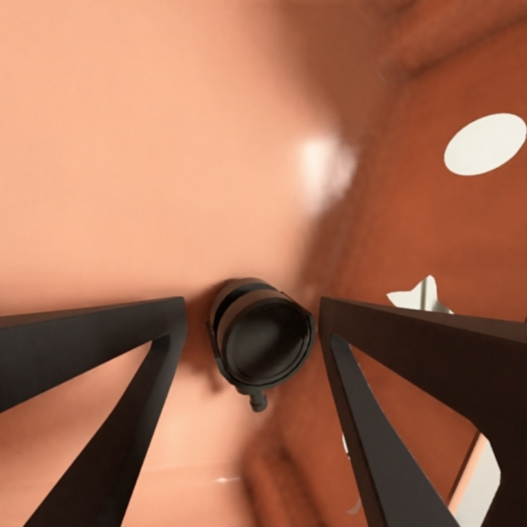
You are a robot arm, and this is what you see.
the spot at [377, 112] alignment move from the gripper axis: Right by 6 cm, up by 8 cm
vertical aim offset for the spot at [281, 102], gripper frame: Up by 8 cm
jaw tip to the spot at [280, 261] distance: 4 cm
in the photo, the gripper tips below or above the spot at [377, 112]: Below
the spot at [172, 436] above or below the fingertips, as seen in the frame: Below
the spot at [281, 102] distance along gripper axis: 4 cm
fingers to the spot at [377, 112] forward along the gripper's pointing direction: 6 cm
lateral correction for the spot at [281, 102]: Right
